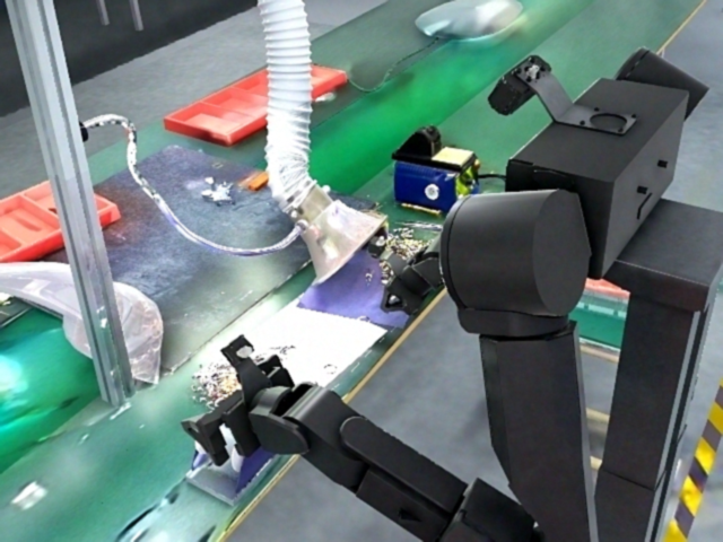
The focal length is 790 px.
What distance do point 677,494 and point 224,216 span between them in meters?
1.42

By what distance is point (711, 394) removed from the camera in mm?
2455

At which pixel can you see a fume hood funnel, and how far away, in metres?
(324, 227), 1.499 metres

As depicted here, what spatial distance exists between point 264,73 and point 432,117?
2.049 feet

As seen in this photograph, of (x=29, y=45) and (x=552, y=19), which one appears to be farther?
(x=552, y=19)

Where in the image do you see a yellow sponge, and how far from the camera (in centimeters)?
(450,158), 177.3 centimeters

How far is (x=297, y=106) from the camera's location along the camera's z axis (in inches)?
60.15

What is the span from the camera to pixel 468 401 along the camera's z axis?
8.174 ft

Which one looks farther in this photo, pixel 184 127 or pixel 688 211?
pixel 184 127

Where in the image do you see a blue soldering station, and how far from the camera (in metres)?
(435,193), 1.772 metres

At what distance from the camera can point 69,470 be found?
1227mm

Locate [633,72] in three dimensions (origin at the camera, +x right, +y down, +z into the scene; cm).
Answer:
(34.1, -24.9, 99.5)

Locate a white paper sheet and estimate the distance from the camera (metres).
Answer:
(333,346), 1.438 metres

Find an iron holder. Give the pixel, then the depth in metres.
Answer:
(420, 146), 1.783 metres

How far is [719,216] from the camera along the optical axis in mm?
921

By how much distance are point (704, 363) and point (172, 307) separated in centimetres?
181.7

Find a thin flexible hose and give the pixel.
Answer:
(107, 119)

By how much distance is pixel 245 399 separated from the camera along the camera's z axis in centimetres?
93.7

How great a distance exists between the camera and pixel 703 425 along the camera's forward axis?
2.35 metres

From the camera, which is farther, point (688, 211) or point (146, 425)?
point (146, 425)

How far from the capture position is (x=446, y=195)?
1770mm

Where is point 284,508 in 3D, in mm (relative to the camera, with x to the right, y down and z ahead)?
(-214, 656, 2187)

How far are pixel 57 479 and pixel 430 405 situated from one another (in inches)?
56.97
